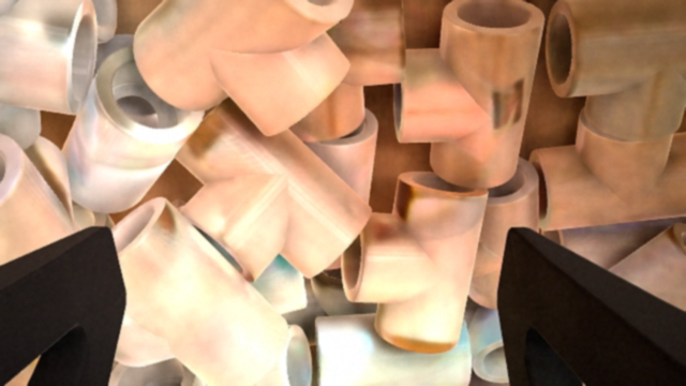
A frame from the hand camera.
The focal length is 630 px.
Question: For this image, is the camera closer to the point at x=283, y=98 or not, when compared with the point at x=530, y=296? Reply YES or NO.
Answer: NO.

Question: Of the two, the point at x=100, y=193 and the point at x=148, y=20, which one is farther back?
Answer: The point at x=100, y=193.

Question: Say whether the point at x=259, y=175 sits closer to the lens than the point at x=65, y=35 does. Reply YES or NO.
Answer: NO.

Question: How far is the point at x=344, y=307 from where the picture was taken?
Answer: ~27.3 cm.

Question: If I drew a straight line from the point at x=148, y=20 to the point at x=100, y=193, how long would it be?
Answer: ~6.6 cm.

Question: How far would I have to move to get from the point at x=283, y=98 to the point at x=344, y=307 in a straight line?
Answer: ~12.7 cm.

